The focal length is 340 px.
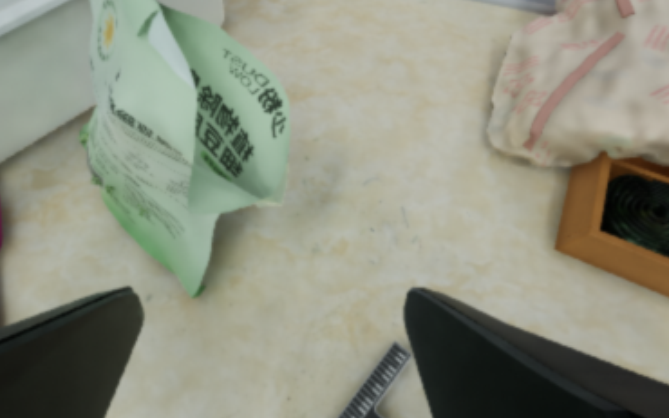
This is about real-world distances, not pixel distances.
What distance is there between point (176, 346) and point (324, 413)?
5.76 inches

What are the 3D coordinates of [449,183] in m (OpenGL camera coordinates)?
(0.124, 0.029, -0.397)

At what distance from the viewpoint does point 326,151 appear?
403 mm

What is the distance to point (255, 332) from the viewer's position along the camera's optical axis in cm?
32.0

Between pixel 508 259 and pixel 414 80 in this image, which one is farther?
pixel 414 80

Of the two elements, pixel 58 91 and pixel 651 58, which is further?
pixel 58 91

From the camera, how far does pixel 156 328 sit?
314mm

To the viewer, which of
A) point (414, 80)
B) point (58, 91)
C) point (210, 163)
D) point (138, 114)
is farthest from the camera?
point (414, 80)

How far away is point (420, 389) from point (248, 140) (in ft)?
0.847

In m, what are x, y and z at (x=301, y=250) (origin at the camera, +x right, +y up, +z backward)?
(-0.038, -0.042, -0.354)

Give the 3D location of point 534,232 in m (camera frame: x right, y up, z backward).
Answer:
(0.203, -0.023, -0.381)

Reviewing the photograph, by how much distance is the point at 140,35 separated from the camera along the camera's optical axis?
20.3cm

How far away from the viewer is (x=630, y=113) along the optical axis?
325 mm

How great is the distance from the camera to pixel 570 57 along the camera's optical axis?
37.3 centimetres

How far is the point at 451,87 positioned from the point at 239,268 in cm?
34.5

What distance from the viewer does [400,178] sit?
39.6 cm

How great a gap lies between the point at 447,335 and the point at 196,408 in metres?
0.297

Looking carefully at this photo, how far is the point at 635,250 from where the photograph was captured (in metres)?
0.326

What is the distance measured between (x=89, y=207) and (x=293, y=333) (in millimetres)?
264

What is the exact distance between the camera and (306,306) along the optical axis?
0.333 m

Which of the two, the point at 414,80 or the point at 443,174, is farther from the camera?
the point at 414,80

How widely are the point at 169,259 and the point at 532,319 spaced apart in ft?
1.150

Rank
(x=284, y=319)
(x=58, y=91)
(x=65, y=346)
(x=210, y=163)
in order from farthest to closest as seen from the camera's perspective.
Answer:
(x=58, y=91), (x=284, y=319), (x=210, y=163), (x=65, y=346)
